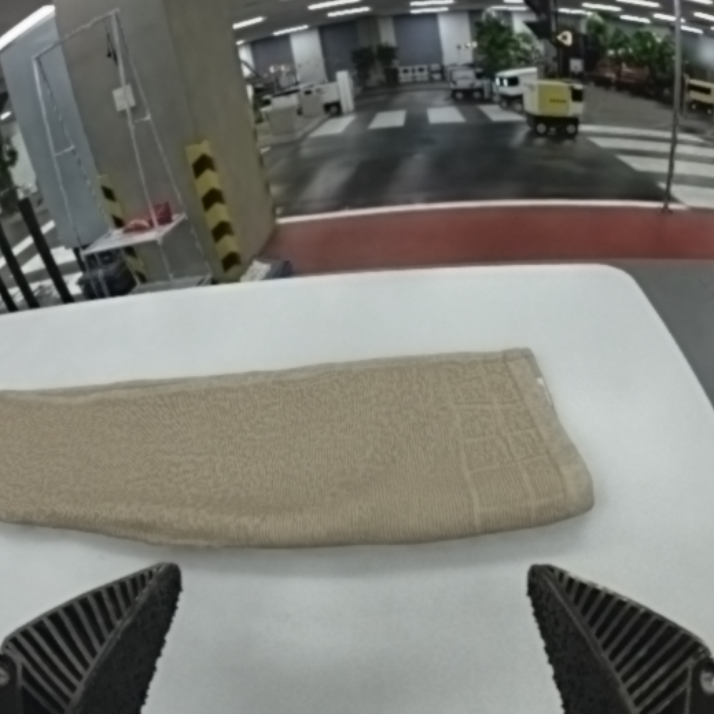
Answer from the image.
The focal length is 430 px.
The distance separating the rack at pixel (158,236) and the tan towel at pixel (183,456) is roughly one hundred seventy-eight centimetres.
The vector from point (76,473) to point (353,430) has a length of twenty-four centimetres.
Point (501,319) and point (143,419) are thirty-three centimetres apart.
